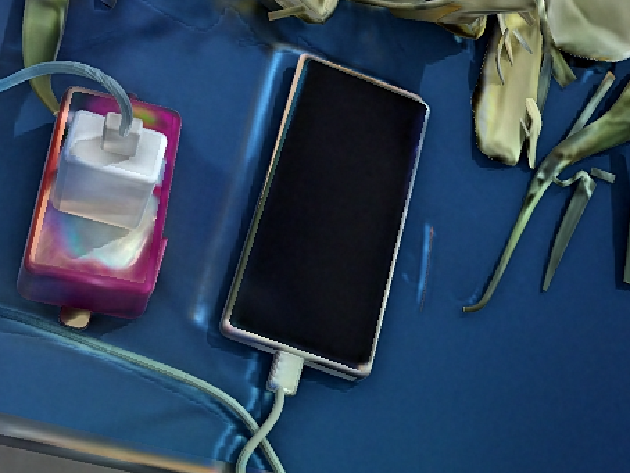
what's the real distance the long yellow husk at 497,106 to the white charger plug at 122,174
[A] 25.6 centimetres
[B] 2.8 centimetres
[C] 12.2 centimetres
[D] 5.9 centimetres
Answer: A
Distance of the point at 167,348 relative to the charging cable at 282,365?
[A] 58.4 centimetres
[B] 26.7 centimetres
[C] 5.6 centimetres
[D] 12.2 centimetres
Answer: C
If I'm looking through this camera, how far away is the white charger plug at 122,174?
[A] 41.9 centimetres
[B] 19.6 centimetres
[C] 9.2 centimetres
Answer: A
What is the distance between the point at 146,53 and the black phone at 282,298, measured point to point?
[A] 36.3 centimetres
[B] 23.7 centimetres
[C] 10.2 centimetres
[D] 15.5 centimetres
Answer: D
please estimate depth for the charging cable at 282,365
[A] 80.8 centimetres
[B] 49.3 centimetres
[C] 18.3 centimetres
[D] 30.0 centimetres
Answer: B
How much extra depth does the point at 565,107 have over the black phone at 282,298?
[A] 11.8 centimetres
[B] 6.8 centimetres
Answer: A
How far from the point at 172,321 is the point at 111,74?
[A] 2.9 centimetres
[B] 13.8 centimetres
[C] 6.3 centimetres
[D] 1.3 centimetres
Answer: B
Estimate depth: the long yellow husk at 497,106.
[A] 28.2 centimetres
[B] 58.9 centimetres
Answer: B
